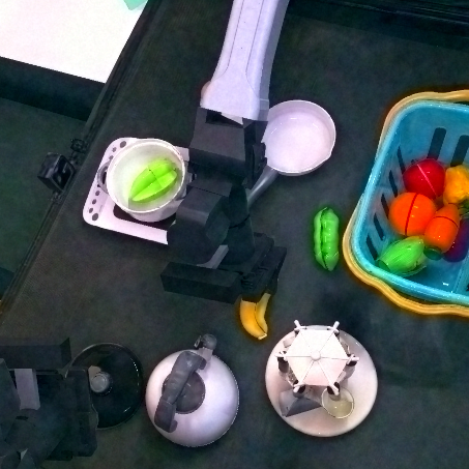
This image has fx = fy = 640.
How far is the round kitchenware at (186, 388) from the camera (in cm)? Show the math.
True span ≈ 12.3 cm
Endpoints: (170, 354), (213, 442)
Apparent span = √((213 - 170)² + (442 - 354)²) = 98 px
Depth = focal length · true span / apparent span = 640 · 12.3 / 98 = 80.3 cm
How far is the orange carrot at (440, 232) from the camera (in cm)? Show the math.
True span ≈ 5.3 cm
Endpoints: (428, 257), (447, 219)
Apparent span = √((447 - 428)² + (257 - 219)²) = 42 px
Depth = focal length · true span / apparent span = 640 · 5.3 / 42 = 80.8 cm
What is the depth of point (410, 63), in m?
0.95
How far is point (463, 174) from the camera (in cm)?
83.6
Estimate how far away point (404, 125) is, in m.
0.81
